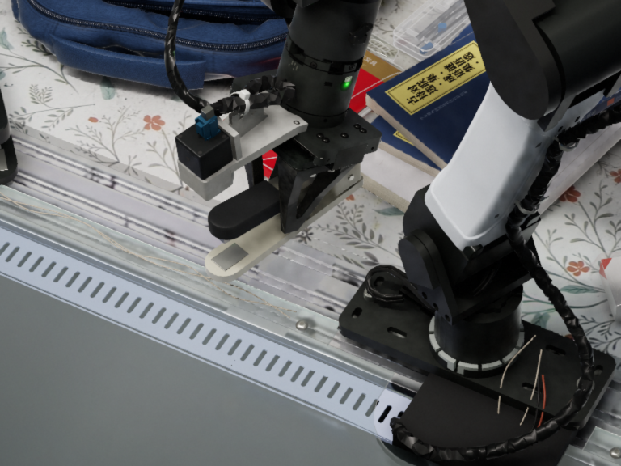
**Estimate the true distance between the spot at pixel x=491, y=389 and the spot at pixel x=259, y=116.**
Just about 0.26m.

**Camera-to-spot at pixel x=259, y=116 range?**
Somewhere near 1.67m.

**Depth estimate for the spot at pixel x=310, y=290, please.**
About 1.79m.

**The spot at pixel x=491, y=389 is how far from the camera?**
Roughly 1.70m.

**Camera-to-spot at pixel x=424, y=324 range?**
I'd say 1.74m.

